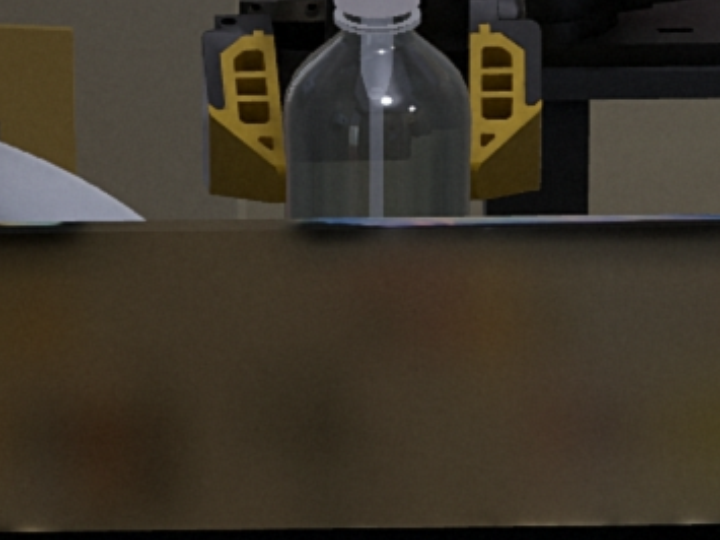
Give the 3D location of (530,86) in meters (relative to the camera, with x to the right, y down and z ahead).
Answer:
(0.060, -0.065, 2.469)

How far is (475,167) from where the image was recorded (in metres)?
2.447

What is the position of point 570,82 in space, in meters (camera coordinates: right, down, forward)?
(0.085, -0.075, 2.814)

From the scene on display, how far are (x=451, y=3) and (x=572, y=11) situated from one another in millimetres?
320

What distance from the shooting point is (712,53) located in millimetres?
2816

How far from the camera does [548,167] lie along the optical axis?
2849mm

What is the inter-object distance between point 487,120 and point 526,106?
15 millimetres

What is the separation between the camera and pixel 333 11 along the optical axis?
98.42 inches

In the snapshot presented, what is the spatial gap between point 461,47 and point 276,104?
0.276 ft

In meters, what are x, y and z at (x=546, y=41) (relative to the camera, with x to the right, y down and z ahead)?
(0.075, -0.091, 2.813)

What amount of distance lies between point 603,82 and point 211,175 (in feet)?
1.241

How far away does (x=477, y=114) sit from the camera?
2460mm

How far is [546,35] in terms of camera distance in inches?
110.70

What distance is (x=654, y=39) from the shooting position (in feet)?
9.245

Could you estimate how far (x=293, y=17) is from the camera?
2512mm

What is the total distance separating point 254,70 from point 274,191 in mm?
54

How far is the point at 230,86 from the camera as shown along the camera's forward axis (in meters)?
2.466

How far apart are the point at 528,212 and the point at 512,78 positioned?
1.266 feet
